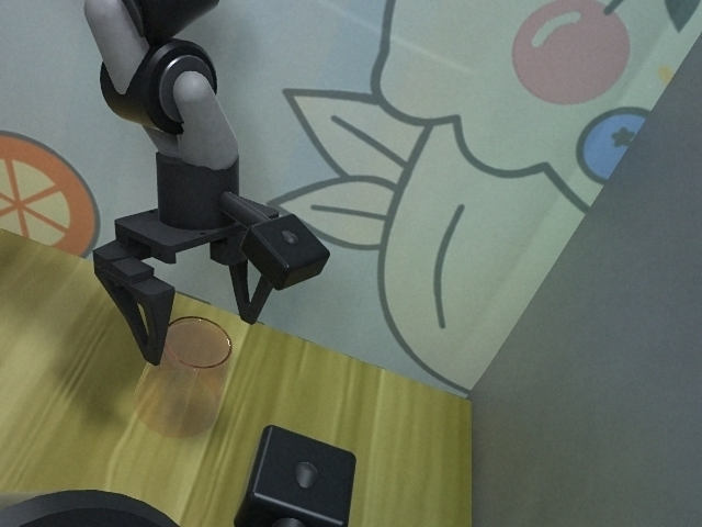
Q: Estimate how far from the lens the pink glass cup located at (167, 389) is.
A: ~60.2cm
Q: Distance between point (414, 299) and point (363, 312) please
A: ~5.2cm
Q: Depth to point (363, 312), please.
A: ~76.2cm
Q: depth of point (414, 299)
A: ~74.5cm
Q: 40cm — is point (134, 351) closer than that to the camera?
A: no
Q: Quick check: how far is point (349, 94) from point (22, 20)?
A: ~26.6cm
Q: I'd like the distance from the camera to point (347, 200).
A: ~68.9cm
Q: Please compute the straight-line distance between the pink glass cup located at (167, 389) and point (353, 428).
A: ~18.3cm
